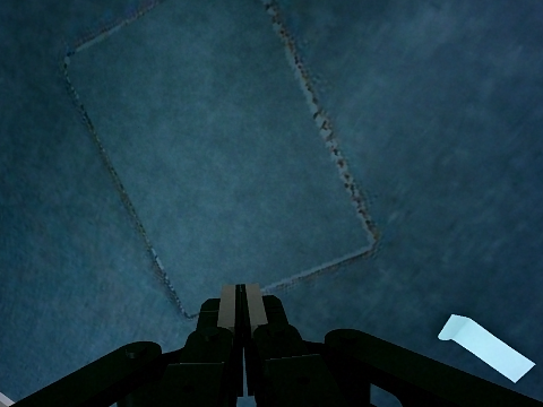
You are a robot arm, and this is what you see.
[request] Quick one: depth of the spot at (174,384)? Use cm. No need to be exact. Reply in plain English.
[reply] The spot at (174,384) lies at roughly 8cm from the camera.
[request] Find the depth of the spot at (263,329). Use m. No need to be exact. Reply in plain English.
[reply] The z-distance from the camera to the spot at (263,329) is 0.11m.
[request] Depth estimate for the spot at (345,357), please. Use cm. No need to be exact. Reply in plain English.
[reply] Looking through the camera, the spot at (345,357) is about 10cm away.
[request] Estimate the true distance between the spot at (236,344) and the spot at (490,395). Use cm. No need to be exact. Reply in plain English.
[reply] The spot at (490,395) lies at a distance from the spot at (236,344) of about 6cm.
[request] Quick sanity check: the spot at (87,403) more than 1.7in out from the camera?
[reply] Yes
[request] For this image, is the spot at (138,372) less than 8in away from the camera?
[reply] Yes
